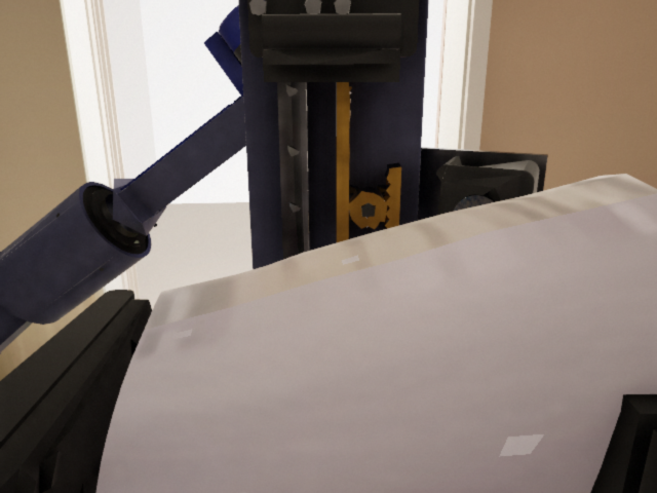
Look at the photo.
[request] What is the depth value of pixel [410, 136]? Answer in a sentence.
[reply] Seen from the camera, pixel [410, 136] lies at a depth of 5.5in.
[request] Of the two, pixel [252, 58] and pixel [482, 223], which one is farther back? Answer in a sentence.
[reply] Of pixel [252, 58] and pixel [482, 223], the one sitting further away is pixel [252, 58].
[request] Distance of pixel [423, 25] from the lens? Answer in a sentence.
[reply] The range from the camera to pixel [423, 25] is 5.1in.
[request] Would you say pixel [306, 74] lies more than 2in from where the camera is? True or false?
[reply] True.
[request] Is pixel [33, 280] nearer to the camera than pixel [576, 383], or the other way round? Answer in a sentence.
[reply] From the camera's viewpoint, the closer of pixel [576, 383] and pixel [33, 280] is pixel [576, 383].
[request] Compute the norm of the vector from pixel [252, 58] to pixel [482, 223]. Answer in a sentence.
[reply] The actual distance between pixel [252, 58] and pixel [482, 223] is close to 3.7in.
